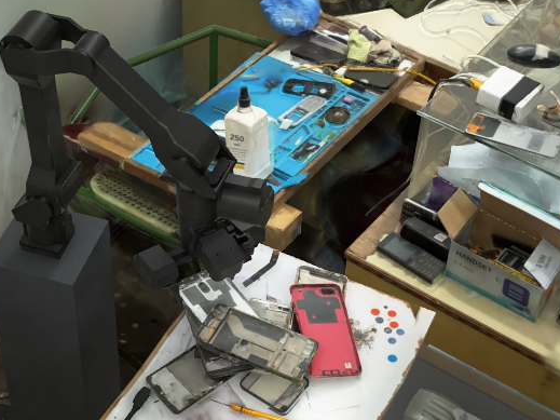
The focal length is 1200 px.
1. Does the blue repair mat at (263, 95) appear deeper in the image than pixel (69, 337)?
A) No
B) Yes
B) Yes
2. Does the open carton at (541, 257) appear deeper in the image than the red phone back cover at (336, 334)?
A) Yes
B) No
A) Yes
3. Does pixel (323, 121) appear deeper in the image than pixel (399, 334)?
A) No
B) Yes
B) Yes
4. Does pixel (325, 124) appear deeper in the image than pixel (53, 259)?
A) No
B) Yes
B) Yes
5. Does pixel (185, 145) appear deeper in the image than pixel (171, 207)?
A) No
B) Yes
A) No
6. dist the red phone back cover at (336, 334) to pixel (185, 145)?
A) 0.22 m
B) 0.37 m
B) 0.37 m
